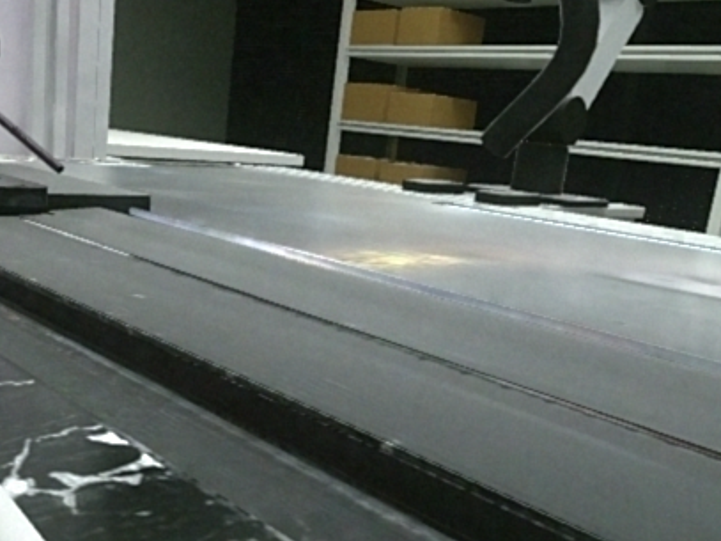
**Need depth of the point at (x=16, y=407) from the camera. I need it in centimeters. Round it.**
17 cm.

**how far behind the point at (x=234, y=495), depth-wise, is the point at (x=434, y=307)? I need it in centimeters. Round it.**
13 cm.

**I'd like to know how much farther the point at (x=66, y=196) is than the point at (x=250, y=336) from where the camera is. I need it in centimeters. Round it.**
21 cm.

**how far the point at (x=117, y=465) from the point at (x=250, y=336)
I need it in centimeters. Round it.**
9 cm.

